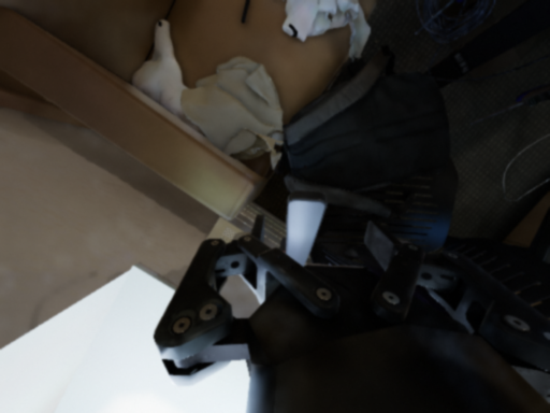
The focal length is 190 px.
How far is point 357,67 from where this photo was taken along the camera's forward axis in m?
0.88

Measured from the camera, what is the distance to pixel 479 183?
1036 mm

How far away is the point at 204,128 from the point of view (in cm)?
49.3

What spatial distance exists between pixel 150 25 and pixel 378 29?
972 mm

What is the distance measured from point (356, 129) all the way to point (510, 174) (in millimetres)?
1164

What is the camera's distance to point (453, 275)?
10.4 cm

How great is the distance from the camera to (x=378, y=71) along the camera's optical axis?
51.1cm

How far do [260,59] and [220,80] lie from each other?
143 mm

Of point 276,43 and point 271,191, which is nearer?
point 276,43

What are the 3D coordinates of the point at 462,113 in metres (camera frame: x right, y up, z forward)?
(0.955, 0.473, 0.958)

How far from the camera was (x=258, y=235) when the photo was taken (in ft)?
0.41

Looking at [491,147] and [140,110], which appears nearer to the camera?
[140,110]

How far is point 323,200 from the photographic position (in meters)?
0.25

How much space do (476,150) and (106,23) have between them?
159.1cm

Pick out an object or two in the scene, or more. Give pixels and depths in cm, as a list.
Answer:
- black backpack (349, 124): 53.5 cm

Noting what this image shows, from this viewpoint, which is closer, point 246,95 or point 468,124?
point 246,95

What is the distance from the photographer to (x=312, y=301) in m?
0.07

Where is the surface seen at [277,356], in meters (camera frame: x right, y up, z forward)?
(0.001, -0.045, 0.057)
